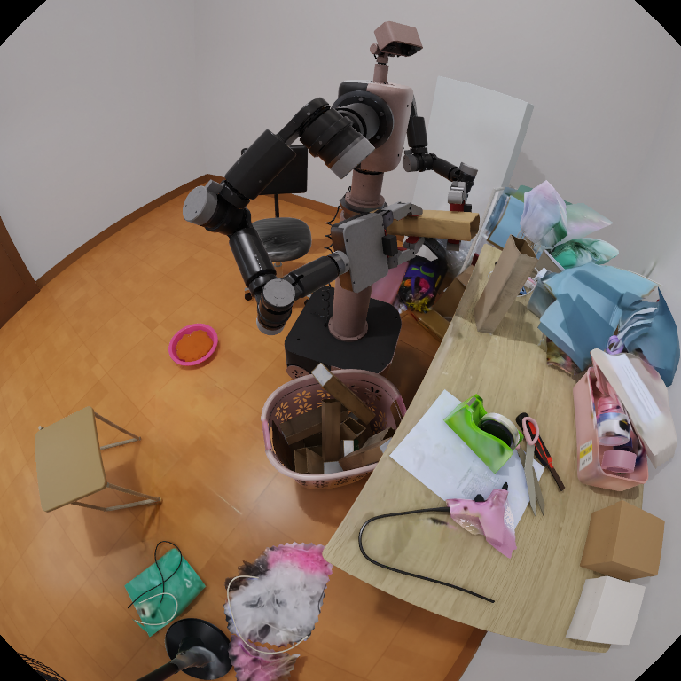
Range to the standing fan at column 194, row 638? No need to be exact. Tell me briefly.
70 centimetres from the camera.
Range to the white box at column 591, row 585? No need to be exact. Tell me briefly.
36 centimetres from the camera.
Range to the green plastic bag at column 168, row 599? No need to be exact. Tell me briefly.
81 centimetres from the camera.
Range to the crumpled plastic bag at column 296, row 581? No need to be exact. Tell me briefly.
84 centimetres from the camera.
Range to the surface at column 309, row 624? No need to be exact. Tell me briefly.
74 centimetres from the camera.
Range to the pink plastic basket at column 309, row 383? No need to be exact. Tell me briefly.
107 centimetres from the camera.
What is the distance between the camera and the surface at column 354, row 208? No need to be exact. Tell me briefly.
Around 95 centimetres.
